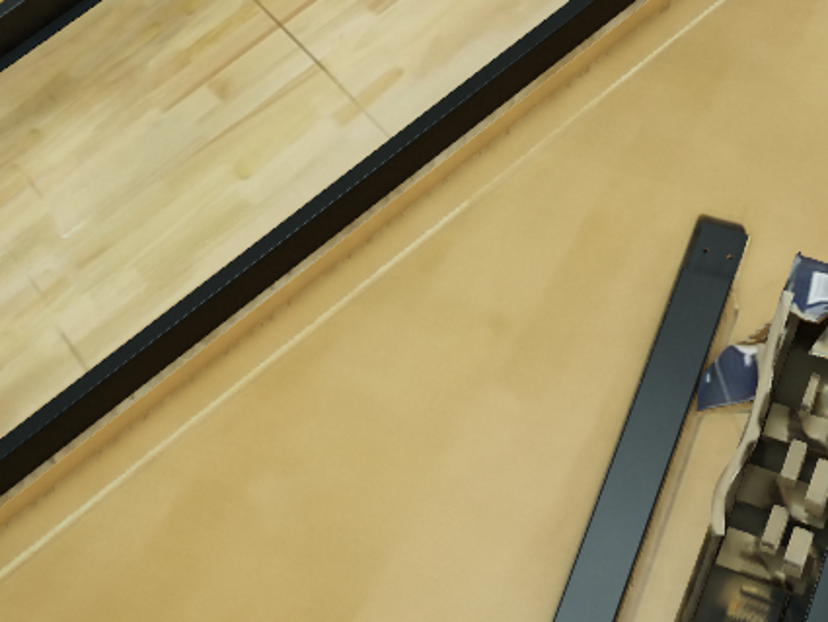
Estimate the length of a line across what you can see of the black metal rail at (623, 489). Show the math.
Actual span: about 6.0 cm
Edges: (604, 483), (658, 502)
Span in pixels = sqrt((658 - 604)^2 + (502 - 483)^2) = 57 px
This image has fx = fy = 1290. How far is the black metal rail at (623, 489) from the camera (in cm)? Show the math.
Depth = focal length * actual span / span in pixels = 1290 * 6.0 / 57 = 135.8 cm
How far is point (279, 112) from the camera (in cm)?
162.9
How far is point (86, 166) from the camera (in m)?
1.637
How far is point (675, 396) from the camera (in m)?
1.387
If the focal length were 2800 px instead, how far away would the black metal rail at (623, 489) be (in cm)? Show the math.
Depth = focal length * actual span / span in pixels = 2800 * 6.0 / 57 = 294.7 cm
